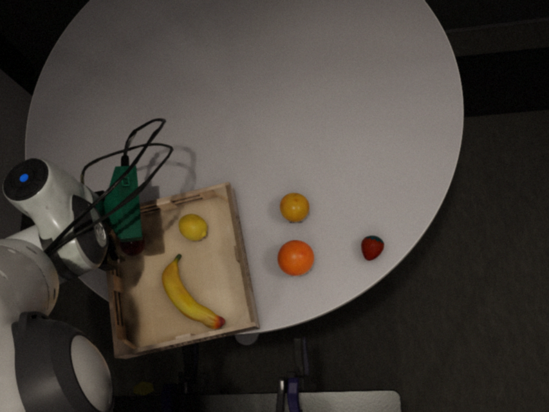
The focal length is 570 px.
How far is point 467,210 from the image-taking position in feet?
6.176

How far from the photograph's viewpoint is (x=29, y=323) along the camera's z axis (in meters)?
0.489

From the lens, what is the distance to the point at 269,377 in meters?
1.827

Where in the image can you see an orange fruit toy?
[301, 262]

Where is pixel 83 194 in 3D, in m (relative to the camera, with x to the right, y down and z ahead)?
(-0.301, -0.019, 0.909)

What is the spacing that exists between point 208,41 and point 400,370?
113.3 centimetres

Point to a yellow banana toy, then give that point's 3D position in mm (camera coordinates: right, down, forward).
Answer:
(187, 302), at (-172, 191, 1135)

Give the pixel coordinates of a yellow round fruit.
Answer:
[291,205]

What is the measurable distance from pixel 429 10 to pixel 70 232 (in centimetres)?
92.7

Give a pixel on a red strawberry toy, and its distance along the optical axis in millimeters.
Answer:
[367,246], 1109 millimeters

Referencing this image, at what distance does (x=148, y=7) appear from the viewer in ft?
4.629

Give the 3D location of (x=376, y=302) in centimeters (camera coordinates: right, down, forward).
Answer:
(33.1, 31.4, 184.2)

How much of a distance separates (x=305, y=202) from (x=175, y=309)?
34.3 centimetres

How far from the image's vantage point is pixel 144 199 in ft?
4.131

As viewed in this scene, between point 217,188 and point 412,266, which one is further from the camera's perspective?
point 412,266

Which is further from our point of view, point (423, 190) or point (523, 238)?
point (523, 238)

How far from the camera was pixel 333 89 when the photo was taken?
126.5 cm

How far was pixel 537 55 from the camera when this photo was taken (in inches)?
78.90

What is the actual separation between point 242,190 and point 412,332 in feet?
2.872

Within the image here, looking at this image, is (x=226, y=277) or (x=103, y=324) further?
(x=103, y=324)

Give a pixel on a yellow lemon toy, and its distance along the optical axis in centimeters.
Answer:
(195, 228), 116.3 centimeters

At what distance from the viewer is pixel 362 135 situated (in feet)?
4.007
